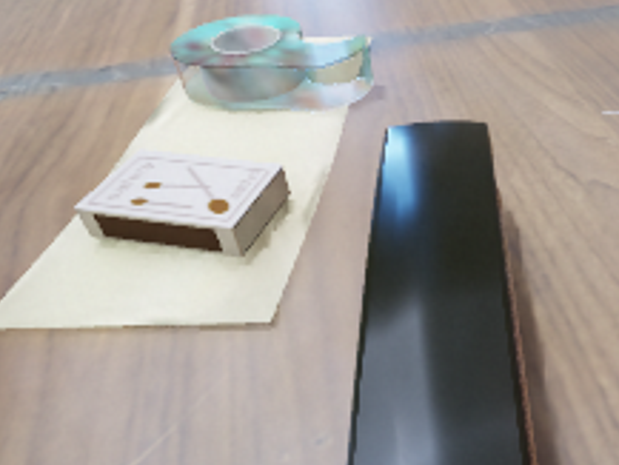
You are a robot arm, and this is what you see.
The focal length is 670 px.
Camera distance of the green tape dispenser located at (261, 78) (mm)? Digits only.
Answer: 291
Camera distance of pixel (523, 38) (mm)? Digits only.
Answer: 322
Camera distance of the yellow paper located at (258, 283) (mm)? Digits only.
Answer: 214
Camera distance of pixel (141, 15) (mm)? Digits only.
Answer: 413
